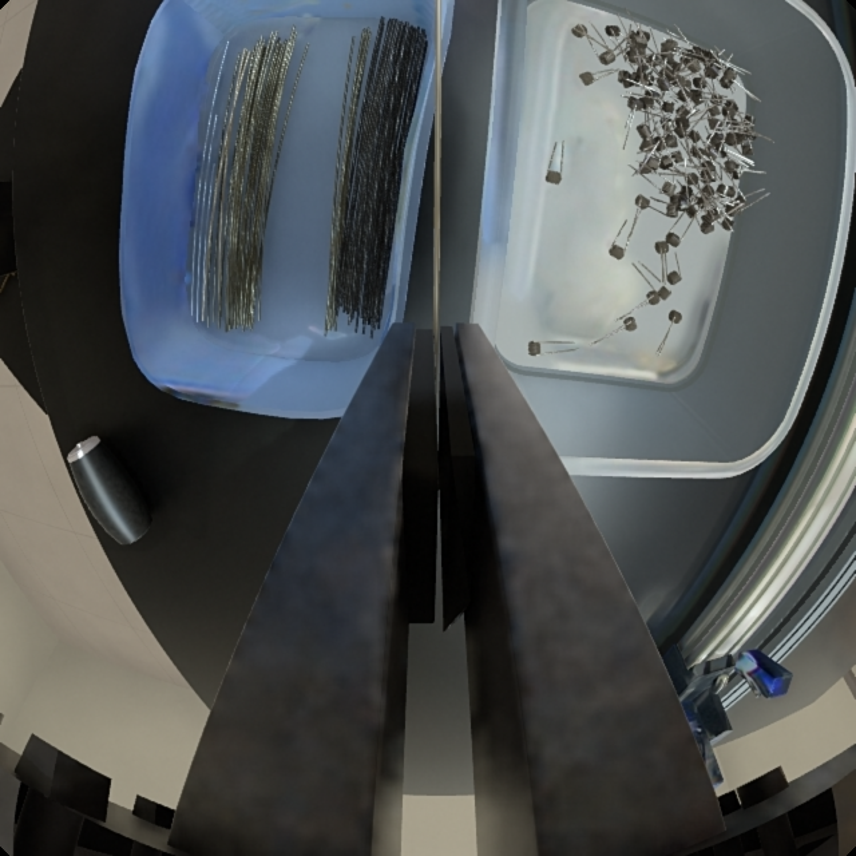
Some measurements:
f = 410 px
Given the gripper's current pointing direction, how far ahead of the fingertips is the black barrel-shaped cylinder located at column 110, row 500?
approximately 3.7 cm
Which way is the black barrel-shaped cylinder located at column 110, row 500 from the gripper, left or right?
left
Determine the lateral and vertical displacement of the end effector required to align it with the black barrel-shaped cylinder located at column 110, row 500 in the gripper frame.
13.9 cm to the left, then 6.7 cm down
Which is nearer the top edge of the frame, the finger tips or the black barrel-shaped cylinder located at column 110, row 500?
the finger tips
